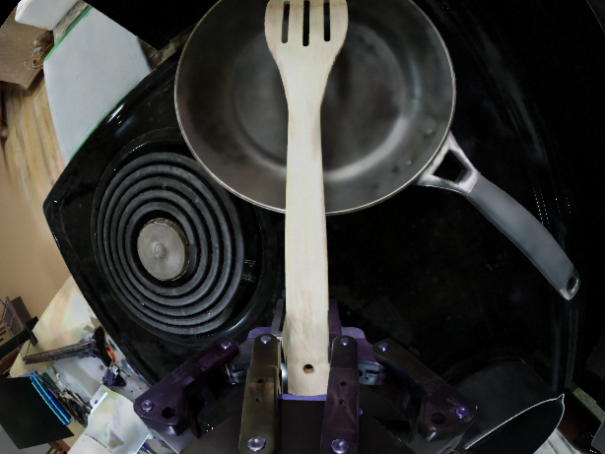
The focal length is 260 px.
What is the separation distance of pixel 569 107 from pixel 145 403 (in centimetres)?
37.4

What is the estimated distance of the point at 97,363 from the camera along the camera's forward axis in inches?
17.74

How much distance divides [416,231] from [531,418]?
1.215ft

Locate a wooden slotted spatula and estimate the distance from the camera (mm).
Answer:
[305,173], 151 mm

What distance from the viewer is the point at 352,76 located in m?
0.194

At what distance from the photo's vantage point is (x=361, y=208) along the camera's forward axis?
17.8 centimetres

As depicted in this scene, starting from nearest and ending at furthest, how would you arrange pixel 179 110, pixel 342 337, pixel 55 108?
pixel 342 337
pixel 179 110
pixel 55 108

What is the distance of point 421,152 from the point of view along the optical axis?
0.179 meters

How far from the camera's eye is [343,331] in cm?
12.8

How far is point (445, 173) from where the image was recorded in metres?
0.220

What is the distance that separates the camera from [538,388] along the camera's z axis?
16.8cm

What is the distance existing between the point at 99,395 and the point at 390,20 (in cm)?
88.2

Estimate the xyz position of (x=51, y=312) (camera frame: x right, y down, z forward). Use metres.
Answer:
(-0.674, 0.211, 0.451)

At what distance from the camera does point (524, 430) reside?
21.0cm

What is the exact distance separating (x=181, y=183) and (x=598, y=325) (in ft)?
1.838

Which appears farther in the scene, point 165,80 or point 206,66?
point 165,80

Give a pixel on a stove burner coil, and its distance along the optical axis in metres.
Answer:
(167, 249), 0.235 metres

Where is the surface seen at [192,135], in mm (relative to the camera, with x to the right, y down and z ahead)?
(-82, -69, 178)

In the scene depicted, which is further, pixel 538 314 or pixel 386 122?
pixel 538 314
